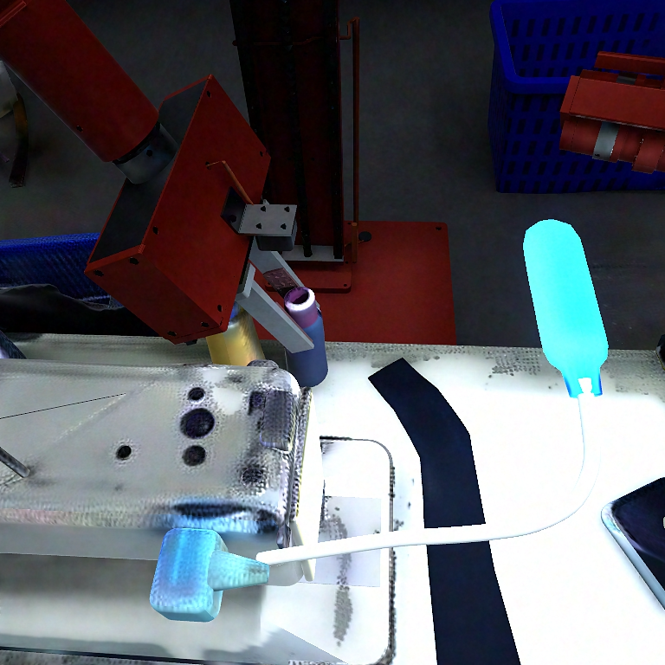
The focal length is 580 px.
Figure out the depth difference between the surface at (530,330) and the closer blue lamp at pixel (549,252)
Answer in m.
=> 1.152
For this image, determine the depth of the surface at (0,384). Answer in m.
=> 0.304
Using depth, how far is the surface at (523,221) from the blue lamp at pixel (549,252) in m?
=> 1.470
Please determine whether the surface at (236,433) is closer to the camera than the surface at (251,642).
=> Yes
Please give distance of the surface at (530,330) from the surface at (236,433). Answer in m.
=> 1.239
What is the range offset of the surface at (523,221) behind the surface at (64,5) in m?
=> 1.344
